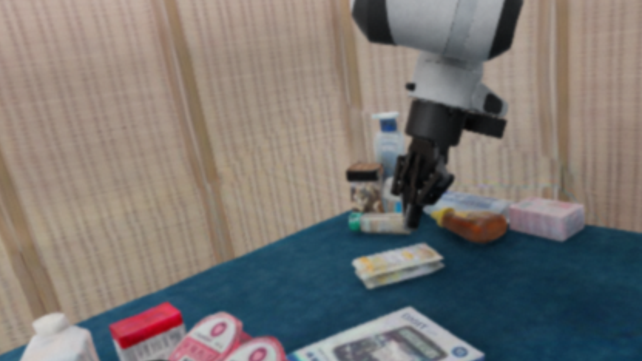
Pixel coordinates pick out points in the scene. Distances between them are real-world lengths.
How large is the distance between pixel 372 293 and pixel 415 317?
13.7cm

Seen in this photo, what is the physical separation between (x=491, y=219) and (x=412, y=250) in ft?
0.455

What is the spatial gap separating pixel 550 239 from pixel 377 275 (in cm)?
29.2

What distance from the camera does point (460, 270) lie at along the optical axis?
26.55 inches

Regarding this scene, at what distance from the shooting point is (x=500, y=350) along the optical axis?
1.584 ft

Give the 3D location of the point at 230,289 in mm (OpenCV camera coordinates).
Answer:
(-132, 165, 734)

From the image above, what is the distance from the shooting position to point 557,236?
718 millimetres

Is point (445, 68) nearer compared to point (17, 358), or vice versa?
point (445, 68)

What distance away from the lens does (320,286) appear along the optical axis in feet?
2.286

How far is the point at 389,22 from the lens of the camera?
20.44 inches

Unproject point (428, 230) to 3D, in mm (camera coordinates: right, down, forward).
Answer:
(193, 90, 843)

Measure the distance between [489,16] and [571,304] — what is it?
0.342 metres

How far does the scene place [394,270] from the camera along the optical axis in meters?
0.667

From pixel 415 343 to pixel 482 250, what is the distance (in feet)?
1.010

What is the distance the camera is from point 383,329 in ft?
1.649

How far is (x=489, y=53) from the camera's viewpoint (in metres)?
0.516

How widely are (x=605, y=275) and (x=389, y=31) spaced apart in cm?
41.6

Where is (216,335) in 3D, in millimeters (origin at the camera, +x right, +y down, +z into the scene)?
(-99, 151, 471)

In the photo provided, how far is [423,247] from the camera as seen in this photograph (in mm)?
719
